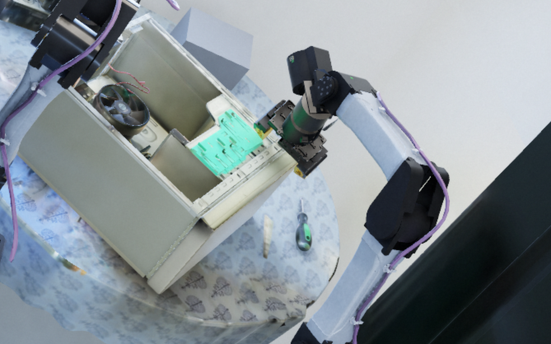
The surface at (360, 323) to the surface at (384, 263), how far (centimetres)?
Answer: 11cm.
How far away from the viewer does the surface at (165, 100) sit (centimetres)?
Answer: 240cm.
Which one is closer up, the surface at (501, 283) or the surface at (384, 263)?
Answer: The surface at (384, 263).
